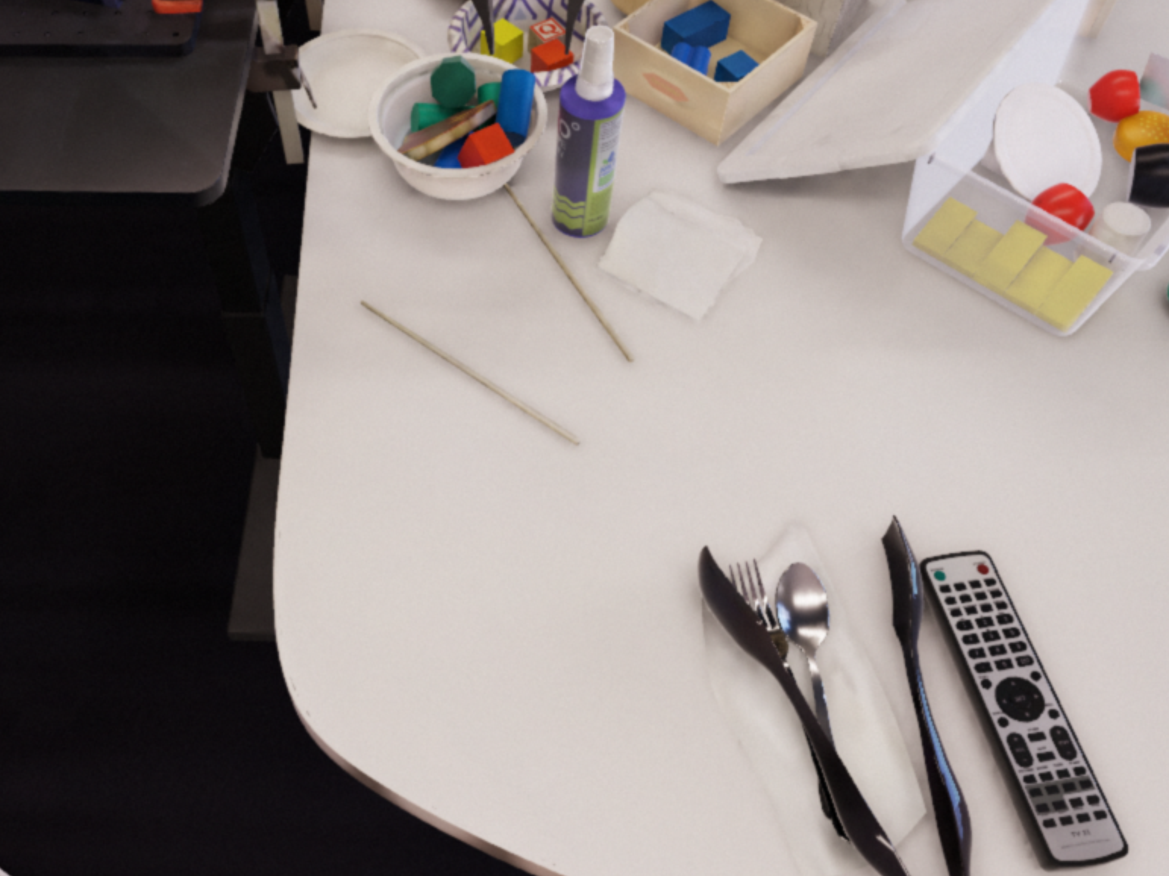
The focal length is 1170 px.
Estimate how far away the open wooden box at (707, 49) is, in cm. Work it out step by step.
Physical span ~ 15.4 cm
Edge pixels: (638, 8), (782, 93)
Span in the image = sqrt((782 - 638)**2 + (93 - 8)**2) = 167 px
Depth = focal length * physical span / span in the image = 1170 * 15.4 / 167 = 107.9 cm
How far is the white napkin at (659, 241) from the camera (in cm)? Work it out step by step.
Physical span ~ 10.4 cm
Edge pixels: (620, 220), (731, 280)
Span in the image = sqrt((731 - 620)**2 + (280 - 220)**2) = 126 px
Depth = focal length * physical span / span in the image = 1170 * 10.4 / 126 = 96.6 cm
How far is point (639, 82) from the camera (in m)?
1.076
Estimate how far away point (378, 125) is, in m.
0.995
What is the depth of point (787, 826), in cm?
71.6
